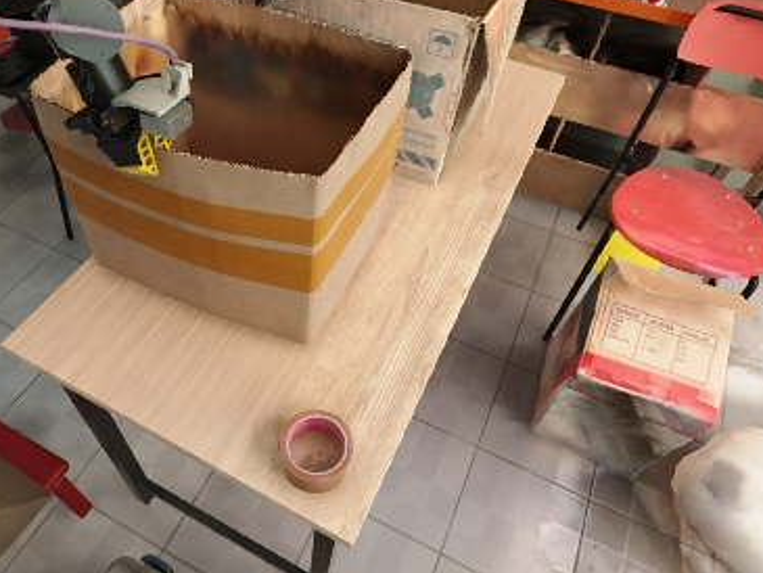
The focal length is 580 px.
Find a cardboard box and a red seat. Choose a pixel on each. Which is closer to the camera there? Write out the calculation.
Cardboard box: pixel (598, 400), depth ~ 131.8 cm
Red seat: pixel (707, 214), depth ~ 154.5 cm
Compare the depths: 131.8 < 154.5
Closer to the camera: cardboard box
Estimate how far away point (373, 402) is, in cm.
83.3
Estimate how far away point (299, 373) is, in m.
0.859
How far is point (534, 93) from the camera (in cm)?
132.6
